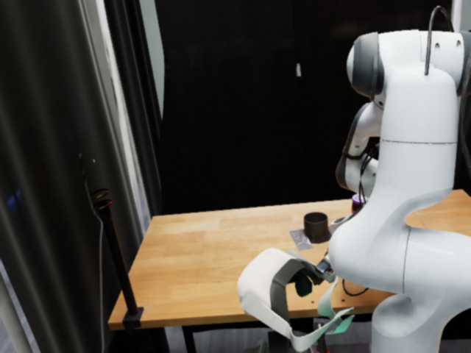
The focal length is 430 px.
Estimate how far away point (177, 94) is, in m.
1.691
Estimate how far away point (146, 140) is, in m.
2.224
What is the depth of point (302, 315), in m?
1.146
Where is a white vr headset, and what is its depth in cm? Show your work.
Position in the image: (262, 293)
Edge pixels: (249, 263), (342, 331)
Size in the image = √((342 - 249)² + (331 - 263)²) = 115 px
Real size ≈ 23.9 cm
Depth = focal length · real size / size in the image = 430 · 23.9 / 115 = 89.4 cm
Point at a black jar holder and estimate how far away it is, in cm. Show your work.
Position in the image: (319, 227)
Edge pixels: (293, 239), (328, 222)
Size in the image = √((328 - 293)² + (239 - 222)²) = 39 px
Real size ≈ 13.1 cm
Depth = focal length · real size / size in the image = 430 · 13.1 / 39 = 144.4 cm
